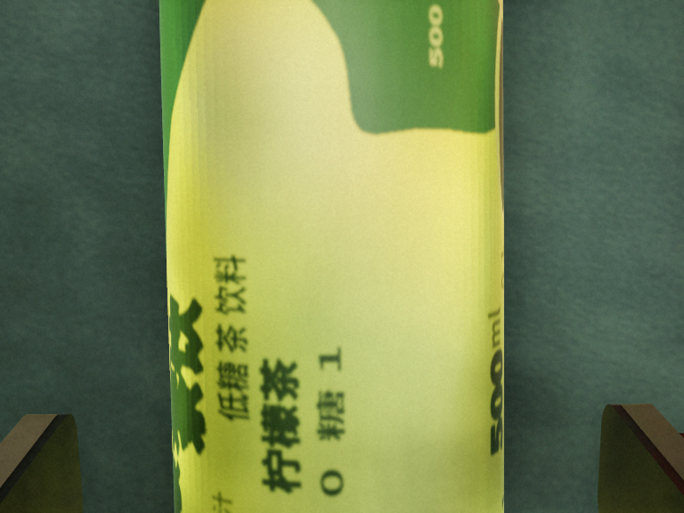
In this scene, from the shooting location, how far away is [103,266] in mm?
190

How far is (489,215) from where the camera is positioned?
142mm

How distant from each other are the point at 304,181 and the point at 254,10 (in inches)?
1.01

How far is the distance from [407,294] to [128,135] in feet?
0.275

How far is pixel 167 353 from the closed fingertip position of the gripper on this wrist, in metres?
0.056

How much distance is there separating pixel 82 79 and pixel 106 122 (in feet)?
0.033

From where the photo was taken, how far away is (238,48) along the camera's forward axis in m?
0.130

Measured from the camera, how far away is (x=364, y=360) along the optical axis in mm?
131

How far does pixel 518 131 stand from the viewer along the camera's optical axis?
0.189 metres

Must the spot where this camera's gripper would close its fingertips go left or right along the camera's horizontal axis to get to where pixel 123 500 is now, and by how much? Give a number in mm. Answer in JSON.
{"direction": "left", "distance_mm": 47}

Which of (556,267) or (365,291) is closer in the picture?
(365,291)

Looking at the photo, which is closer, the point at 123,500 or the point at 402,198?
the point at 402,198

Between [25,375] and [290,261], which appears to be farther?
[25,375]

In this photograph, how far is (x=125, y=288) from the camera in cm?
19.0

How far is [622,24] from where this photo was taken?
0.187m

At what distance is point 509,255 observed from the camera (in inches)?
7.51

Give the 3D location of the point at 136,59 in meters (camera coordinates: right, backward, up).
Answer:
(-0.043, -0.186, 0.041)

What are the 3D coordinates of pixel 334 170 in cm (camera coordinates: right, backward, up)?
(-0.1, -12.8, 1.2)

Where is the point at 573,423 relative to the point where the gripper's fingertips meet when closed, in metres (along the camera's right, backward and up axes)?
(0.051, -0.043, -0.004)

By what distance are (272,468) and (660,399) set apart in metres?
0.101

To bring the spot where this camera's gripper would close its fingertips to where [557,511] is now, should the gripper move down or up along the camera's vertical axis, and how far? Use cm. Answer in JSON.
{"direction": "down", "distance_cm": 2.4}

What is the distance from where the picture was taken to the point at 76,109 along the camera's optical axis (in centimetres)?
18.7

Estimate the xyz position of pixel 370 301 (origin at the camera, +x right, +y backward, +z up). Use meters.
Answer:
(0.004, -0.130, -0.007)

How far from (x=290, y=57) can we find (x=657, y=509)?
8.1 centimetres

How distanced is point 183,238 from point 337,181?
0.029 m
